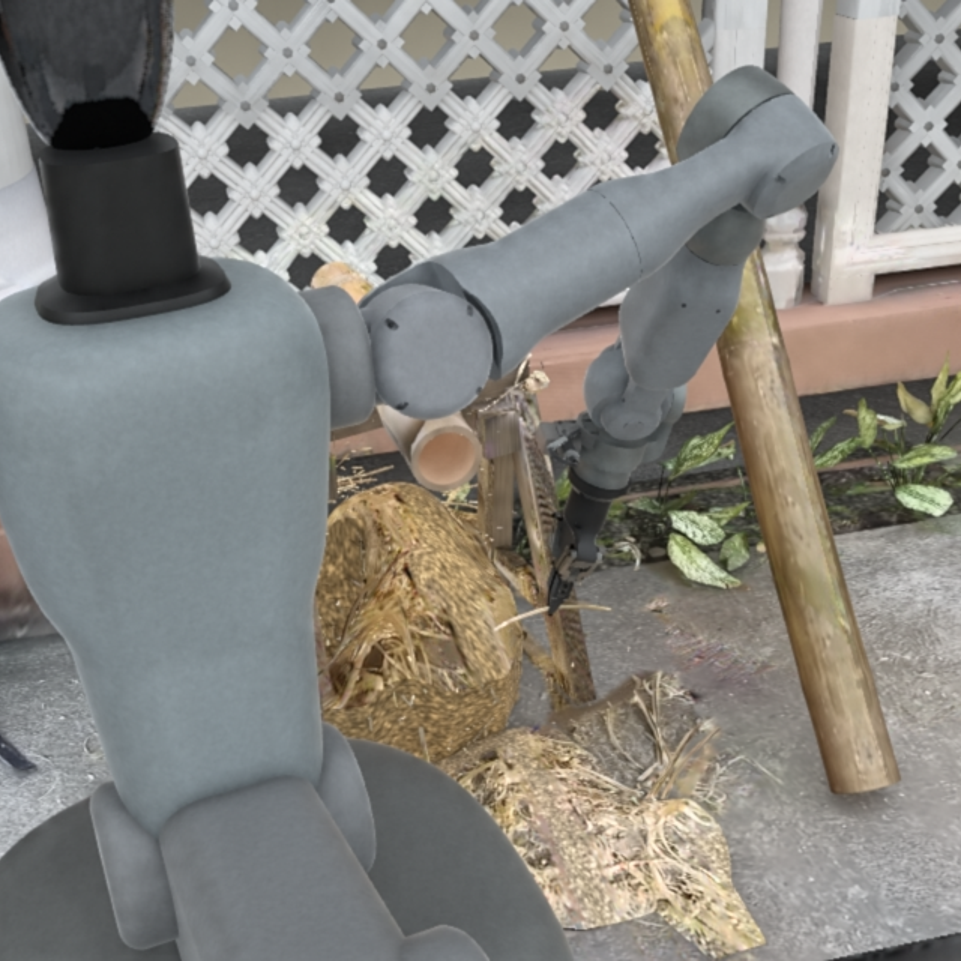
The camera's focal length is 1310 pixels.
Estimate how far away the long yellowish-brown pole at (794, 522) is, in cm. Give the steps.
True span ~ 8.3 cm
Endpoints: (761, 532), (827, 514)
Apparent span = sqrt((827 - 761)**2 + (532 - 514)**2) = 68 px
Distance from the camera = focal length * true span / apparent span = 1310 * 8.3 / 68 = 159.9 cm
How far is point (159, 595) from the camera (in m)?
0.947
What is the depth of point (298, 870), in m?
0.909
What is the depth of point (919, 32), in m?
2.097
